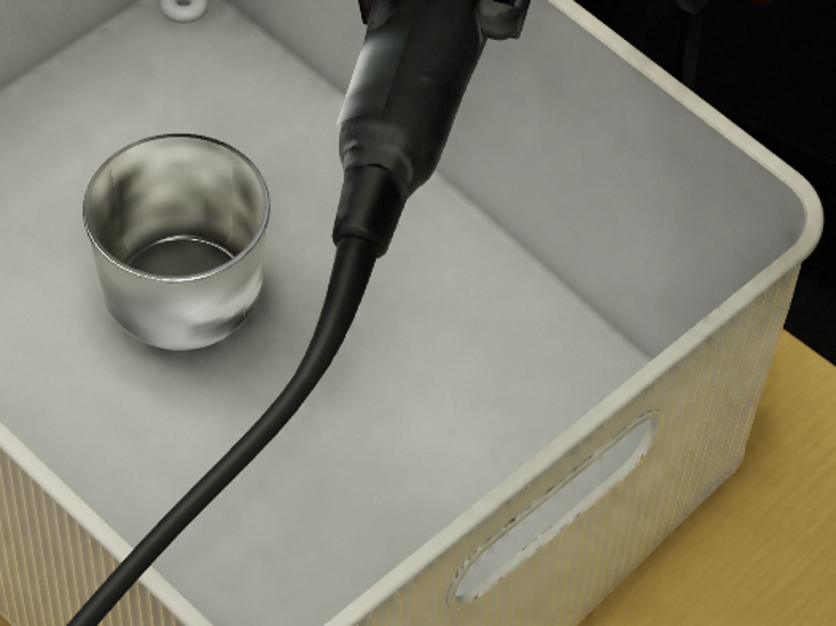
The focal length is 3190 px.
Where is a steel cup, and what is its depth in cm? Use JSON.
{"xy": [139, 204], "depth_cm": 133.6}
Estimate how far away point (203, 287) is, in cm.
127.3
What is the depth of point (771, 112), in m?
2.20
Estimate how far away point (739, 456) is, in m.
1.28
